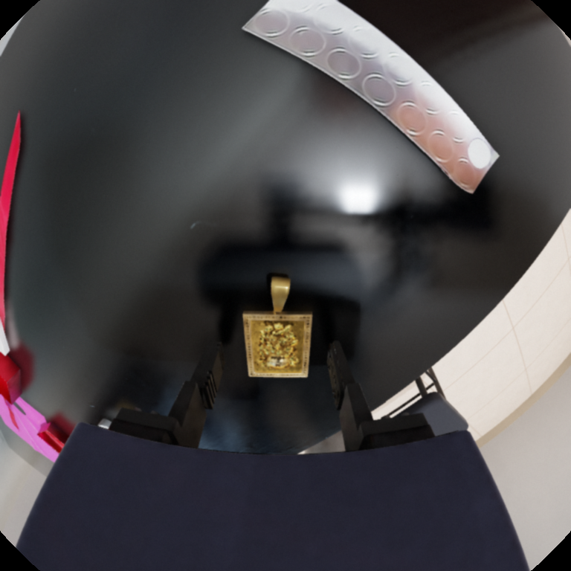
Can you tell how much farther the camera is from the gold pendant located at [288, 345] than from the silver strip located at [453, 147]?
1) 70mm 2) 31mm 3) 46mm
3
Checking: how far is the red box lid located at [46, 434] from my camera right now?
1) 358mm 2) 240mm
2
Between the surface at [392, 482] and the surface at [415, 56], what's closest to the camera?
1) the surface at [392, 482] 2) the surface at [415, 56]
1
